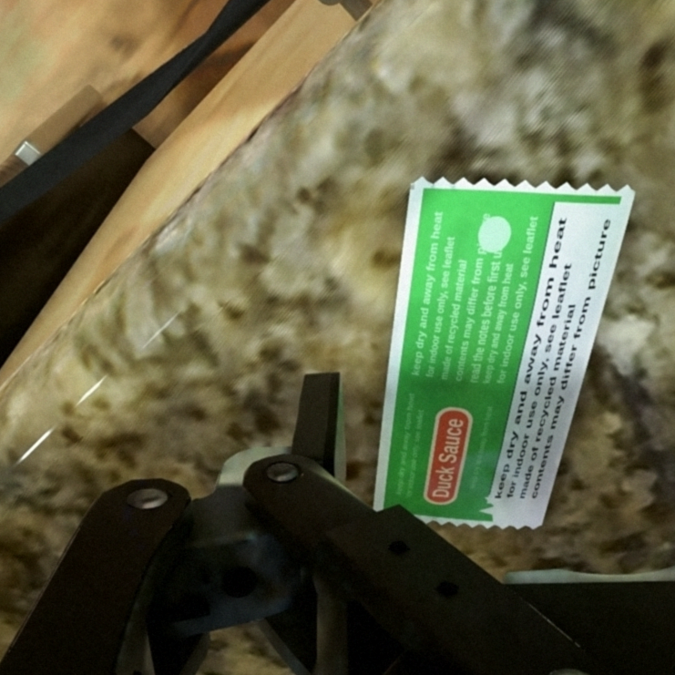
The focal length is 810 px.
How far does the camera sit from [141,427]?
0.629 feet

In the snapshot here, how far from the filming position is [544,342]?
6.69 inches

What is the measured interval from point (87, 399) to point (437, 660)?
130mm

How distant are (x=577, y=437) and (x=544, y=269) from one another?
5.0 centimetres

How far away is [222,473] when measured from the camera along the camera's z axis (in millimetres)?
129

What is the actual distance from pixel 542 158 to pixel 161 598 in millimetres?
105

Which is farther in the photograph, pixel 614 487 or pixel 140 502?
pixel 614 487

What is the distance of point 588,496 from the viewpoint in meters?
0.200

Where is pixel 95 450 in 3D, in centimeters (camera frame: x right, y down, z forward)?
(-5.8, 2.7, 19.6)

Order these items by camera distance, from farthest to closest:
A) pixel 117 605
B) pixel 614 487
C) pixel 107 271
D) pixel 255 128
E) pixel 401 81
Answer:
pixel 107 271 > pixel 614 487 > pixel 255 128 > pixel 401 81 > pixel 117 605

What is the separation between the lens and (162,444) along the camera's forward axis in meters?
0.194

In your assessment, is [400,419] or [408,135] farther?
[400,419]

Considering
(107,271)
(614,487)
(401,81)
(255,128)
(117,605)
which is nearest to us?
(117,605)

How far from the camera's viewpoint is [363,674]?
100 millimetres

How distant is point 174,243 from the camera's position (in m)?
0.176

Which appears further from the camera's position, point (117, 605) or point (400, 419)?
point (400, 419)

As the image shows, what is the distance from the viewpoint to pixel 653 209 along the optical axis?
6.32 inches

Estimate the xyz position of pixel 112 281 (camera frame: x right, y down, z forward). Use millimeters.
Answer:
(-51, -13, 188)

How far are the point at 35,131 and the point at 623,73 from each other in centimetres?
76.0

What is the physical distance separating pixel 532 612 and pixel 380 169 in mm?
98

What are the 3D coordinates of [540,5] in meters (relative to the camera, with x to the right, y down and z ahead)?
(0.036, -0.059, 0.142)

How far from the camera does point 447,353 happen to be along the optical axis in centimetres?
17.2

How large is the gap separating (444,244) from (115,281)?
0.077 metres
